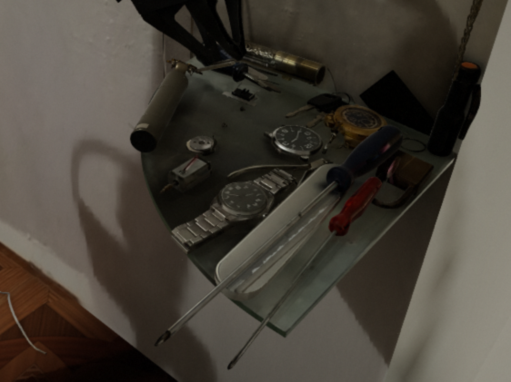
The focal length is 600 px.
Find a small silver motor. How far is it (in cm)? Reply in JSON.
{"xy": [179, 176], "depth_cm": 45.6}
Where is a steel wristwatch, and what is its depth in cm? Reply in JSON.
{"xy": [243, 208], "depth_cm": 43.3}
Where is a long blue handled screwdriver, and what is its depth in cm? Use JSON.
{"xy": [369, 155], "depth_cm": 47.0}
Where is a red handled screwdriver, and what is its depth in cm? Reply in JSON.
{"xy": [347, 217], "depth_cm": 43.5}
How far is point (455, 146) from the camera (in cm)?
55.4
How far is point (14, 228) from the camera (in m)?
1.33
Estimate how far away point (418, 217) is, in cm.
61.9
